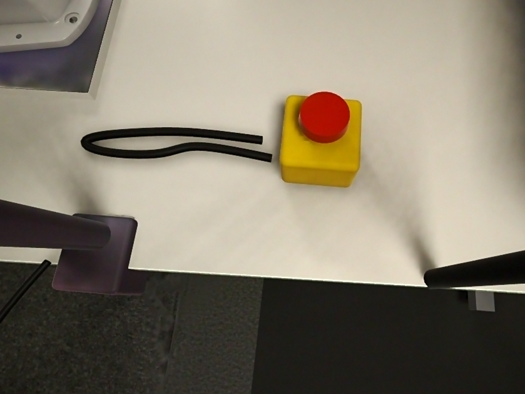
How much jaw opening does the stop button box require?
6.9 centimeters
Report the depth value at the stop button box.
29.5 centimeters
